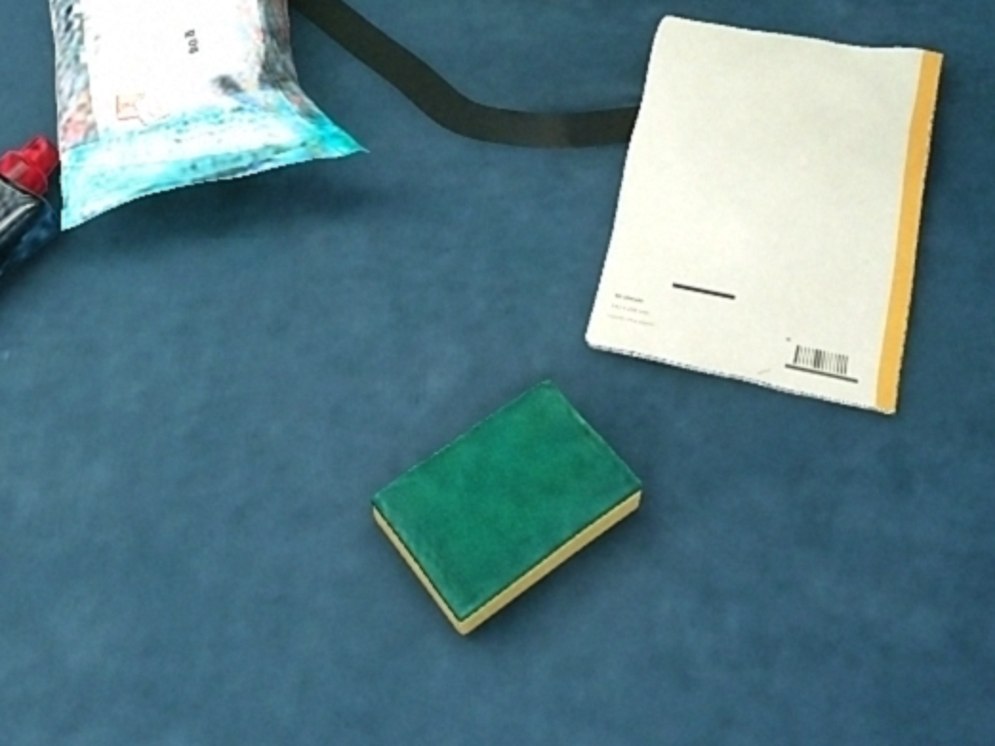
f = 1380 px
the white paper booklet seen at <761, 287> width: 0.144 m
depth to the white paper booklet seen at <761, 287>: 0.667 m
